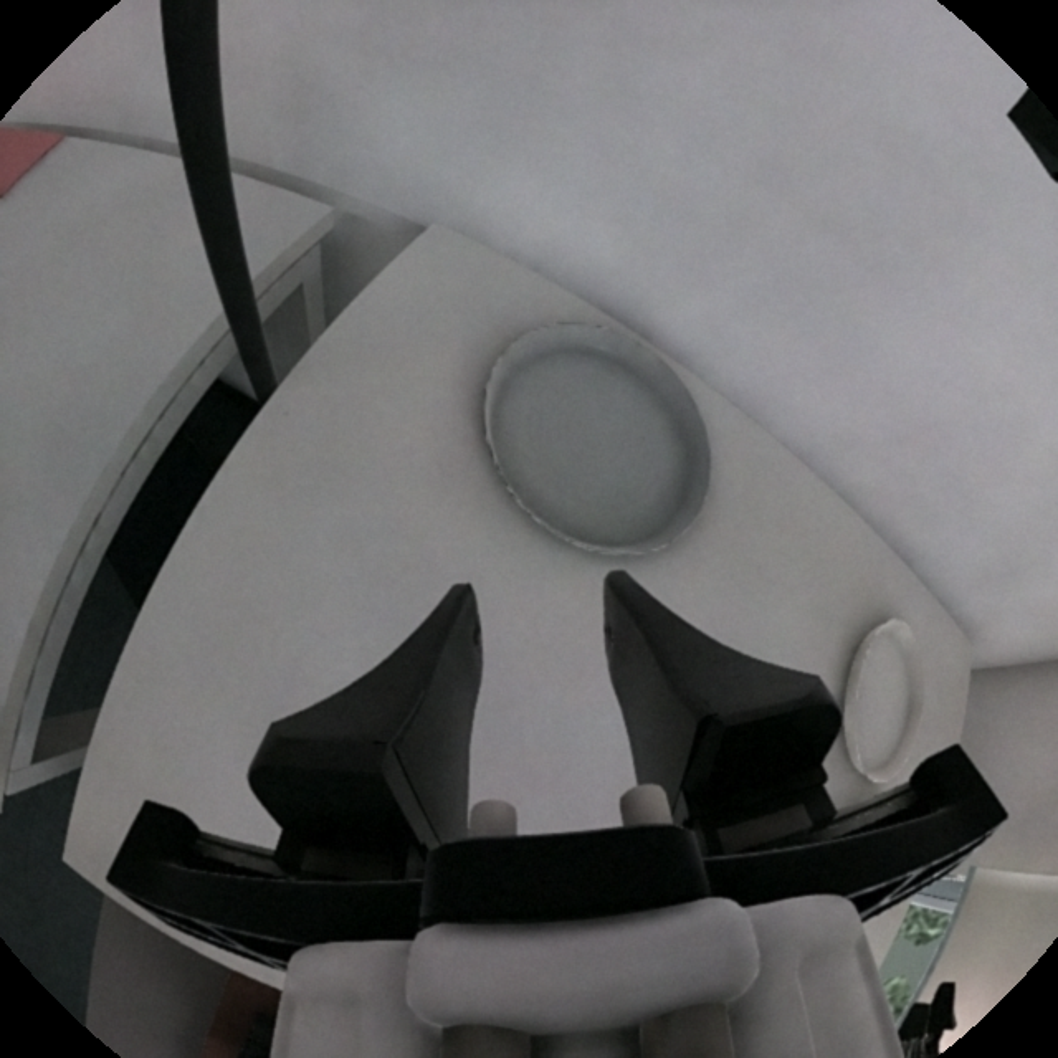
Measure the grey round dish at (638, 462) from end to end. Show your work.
Real size ≈ 18.7 cm
Endpoints: (507, 348), (687, 528)
Size in pixels = √((687 - 507)² + (528 - 348)²) = 255 px
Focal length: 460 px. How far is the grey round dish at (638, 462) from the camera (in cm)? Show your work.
Distance from the camera = focal length × real size / size in pixels = 460 × 18.7 / 255 = 33.7 cm
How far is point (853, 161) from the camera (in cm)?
16.3
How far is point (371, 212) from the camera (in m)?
0.355
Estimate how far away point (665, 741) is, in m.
0.065
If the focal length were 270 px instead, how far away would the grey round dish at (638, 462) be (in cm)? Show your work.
Distance from the camera = focal length × real size / size in pixels = 270 × 18.7 / 255 = 19.8 cm
